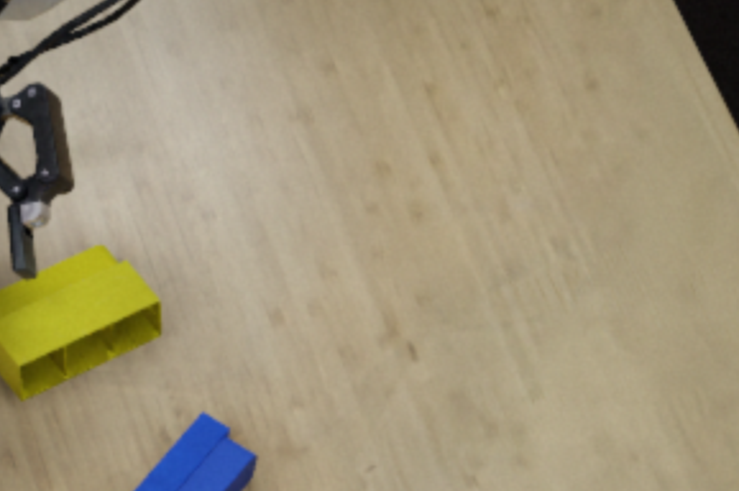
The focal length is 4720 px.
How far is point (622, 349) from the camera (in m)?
2.72
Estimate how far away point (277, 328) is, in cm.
273.9
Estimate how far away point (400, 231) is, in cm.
278.6
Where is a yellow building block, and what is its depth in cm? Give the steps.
Pixel: (16, 323)
Edge pixels: (44, 268), (91, 368)
Apparent span = √((91 - 44)² + (368 - 268)²) = 110 px
True span ≈ 6.4 cm
Depth = focal length · true span / apparent span = 4720 · 6.4 / 110 = 274.6 cm
